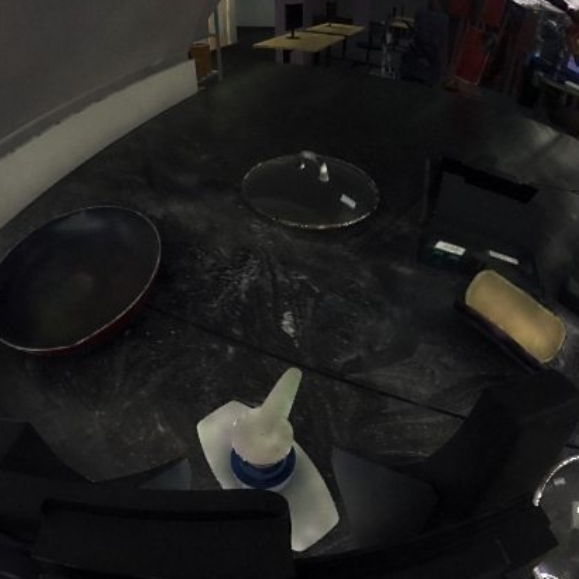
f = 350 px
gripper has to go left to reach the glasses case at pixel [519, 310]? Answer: Nope.
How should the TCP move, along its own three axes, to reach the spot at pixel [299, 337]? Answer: 59 mm right, 78 mm down, 234 mm forward.
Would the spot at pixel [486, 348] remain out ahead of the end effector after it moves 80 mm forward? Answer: Yep.
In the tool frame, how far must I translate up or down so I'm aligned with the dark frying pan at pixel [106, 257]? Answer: 25 mm down.
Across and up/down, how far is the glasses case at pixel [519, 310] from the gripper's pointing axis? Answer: 352 mm right, 46 mm down.
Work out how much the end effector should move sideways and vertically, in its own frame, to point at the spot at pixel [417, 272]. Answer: 238 mm right, 31 mm down.
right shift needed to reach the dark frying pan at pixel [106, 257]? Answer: Nope.
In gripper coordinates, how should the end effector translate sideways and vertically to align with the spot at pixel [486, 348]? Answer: 291 mm right, 85 mm down.
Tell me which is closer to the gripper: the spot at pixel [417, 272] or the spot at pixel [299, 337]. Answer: spot at pixel [299, 337]
